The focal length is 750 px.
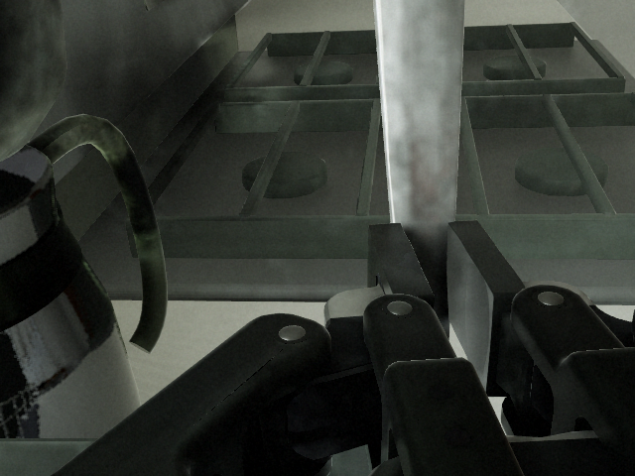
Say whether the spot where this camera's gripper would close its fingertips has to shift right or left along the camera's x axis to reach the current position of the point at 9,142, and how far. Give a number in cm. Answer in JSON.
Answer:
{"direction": "left", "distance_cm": 13.0}

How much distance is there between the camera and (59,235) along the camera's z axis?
30.2 centimetres

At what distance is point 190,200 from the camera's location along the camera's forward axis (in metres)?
0.714

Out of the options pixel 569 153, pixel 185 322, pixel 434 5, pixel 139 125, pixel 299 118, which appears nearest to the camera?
pixel 434 5

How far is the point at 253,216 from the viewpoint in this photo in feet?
1.936

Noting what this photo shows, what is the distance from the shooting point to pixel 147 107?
81.7cm

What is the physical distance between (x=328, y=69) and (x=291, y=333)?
95.4 cm

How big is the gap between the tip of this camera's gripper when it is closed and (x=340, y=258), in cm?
42.4

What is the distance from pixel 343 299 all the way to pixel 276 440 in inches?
1.16

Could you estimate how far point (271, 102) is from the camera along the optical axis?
857mm

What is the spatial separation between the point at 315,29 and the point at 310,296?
0.940 m

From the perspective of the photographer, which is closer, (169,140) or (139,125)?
(139,125)

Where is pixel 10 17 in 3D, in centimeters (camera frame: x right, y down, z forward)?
(-9.6, -6.9, 23.5)

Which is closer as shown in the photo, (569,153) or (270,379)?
(270,379)

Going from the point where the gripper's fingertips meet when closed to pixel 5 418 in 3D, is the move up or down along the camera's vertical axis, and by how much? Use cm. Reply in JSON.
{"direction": "down", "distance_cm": 6.1}

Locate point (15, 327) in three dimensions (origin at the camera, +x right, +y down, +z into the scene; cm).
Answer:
(-11.1, 3.3, 27.7)

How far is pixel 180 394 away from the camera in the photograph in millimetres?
102

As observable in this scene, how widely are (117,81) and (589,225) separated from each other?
42.4 centimetres

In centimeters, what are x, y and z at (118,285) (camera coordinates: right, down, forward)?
(-15.3, 3.6, 58.0)

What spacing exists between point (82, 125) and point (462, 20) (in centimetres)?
23.2

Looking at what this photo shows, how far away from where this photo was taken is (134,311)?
0.557 metres

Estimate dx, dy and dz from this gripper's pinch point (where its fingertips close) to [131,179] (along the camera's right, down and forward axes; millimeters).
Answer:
(-116, -34, 208)

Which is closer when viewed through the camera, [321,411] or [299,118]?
[321,411]

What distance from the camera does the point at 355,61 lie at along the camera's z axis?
3.733 ft

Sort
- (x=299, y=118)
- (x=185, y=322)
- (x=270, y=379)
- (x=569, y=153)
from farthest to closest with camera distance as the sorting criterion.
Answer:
(x=299, y=118)
(x=569, y=153)
(x=185, y=322)
(x=270, y=379)

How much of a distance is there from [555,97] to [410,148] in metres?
0.709

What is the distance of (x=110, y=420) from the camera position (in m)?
0.319
